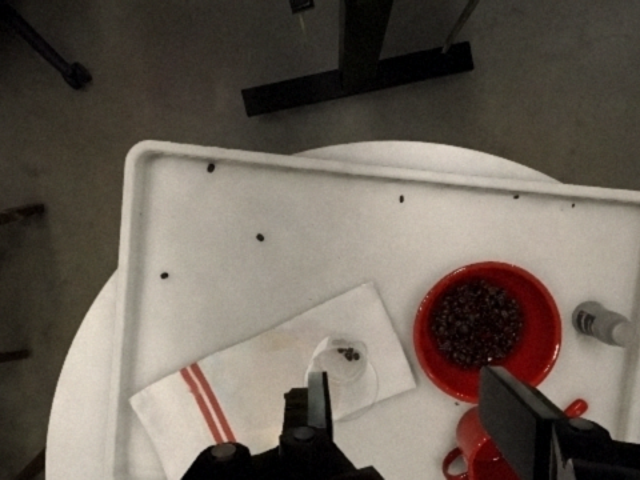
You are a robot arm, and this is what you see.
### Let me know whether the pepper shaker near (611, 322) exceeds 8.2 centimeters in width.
no

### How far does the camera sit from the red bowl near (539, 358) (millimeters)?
522 millimeters

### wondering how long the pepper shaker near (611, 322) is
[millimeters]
75 millimeters

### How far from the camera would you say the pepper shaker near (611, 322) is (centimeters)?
49.6 centimeters

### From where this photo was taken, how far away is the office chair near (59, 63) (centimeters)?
119.4 centimeters

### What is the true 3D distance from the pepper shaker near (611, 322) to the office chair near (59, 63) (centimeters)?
134.7 centimeters

